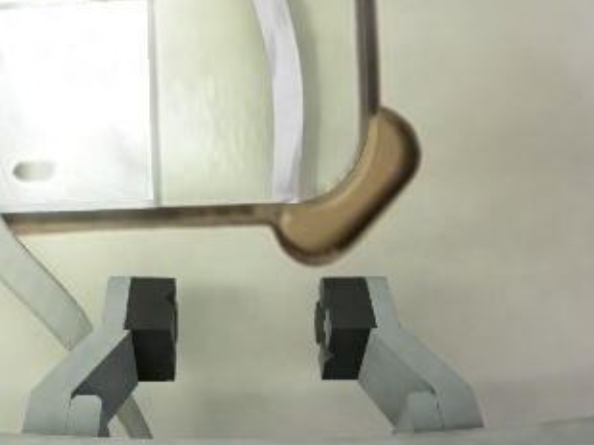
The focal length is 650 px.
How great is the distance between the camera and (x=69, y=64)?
15.8 cm

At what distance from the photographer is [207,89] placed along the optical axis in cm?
16.5

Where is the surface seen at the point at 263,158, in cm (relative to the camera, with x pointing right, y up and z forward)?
(-0.9, 1.7, 16.9)

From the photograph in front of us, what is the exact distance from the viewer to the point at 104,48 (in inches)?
6.27

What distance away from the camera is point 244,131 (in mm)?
167

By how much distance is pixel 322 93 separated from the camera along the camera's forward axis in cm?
16.9

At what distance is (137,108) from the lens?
16.2 cm

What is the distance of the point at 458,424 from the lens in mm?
112

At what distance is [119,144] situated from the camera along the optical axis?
0.534ft

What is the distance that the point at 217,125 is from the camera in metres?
0.17
